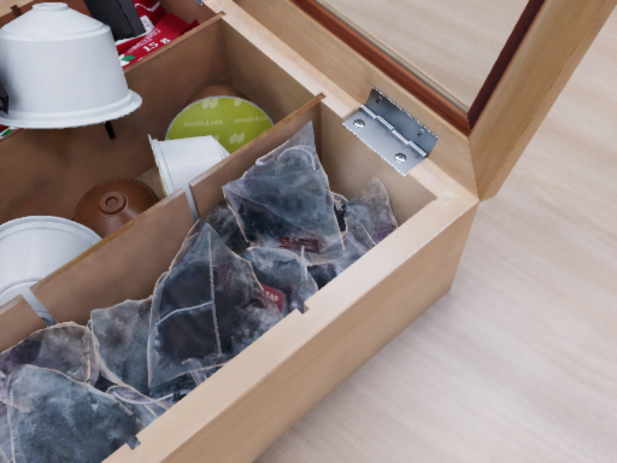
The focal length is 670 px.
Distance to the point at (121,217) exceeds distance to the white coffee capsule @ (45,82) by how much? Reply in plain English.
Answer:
Relative to the white coffee capsule @ (45,82), the point at (121,217) is further back by 7.2cm.
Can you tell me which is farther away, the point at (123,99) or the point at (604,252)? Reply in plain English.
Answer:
Depth comparison of the point at (123,99) and the point at (604,252): the farther is the point at (604,252).
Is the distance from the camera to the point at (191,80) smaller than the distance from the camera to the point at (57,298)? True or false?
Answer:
false
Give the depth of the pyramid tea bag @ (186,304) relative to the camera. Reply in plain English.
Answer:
Along the camera's viewing axis, the pyramid tea bag @ (186,304) is 23.8cm out.
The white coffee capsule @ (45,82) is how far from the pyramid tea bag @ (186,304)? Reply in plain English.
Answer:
The actual distance between the pyramid tea bag @ (186,304) and the white coffee capsule @ (45,82) is close to 8.8cm.
